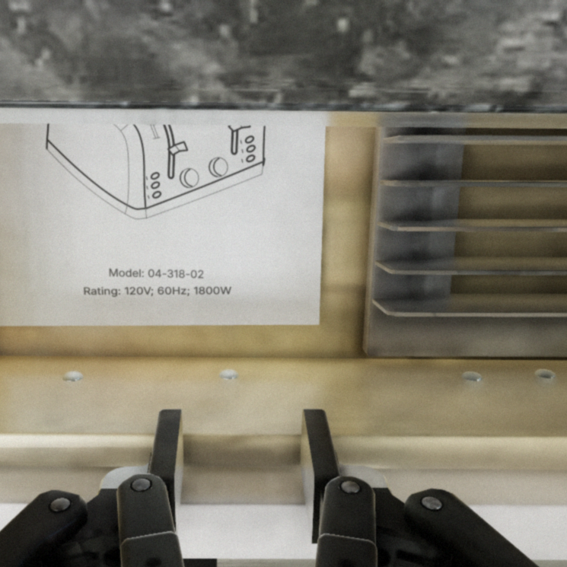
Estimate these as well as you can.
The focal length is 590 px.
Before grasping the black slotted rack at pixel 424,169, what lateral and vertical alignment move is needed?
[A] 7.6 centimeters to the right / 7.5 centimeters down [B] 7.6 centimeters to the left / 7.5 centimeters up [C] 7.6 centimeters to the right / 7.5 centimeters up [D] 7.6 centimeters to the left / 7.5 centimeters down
[C]
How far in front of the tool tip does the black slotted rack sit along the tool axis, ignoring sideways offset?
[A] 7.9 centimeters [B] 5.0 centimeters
[A]
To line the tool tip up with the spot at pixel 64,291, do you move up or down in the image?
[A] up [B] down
[A]
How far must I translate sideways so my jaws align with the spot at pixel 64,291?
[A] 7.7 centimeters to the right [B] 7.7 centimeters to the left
[B]
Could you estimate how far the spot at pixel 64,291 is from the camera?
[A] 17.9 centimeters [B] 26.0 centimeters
[B]
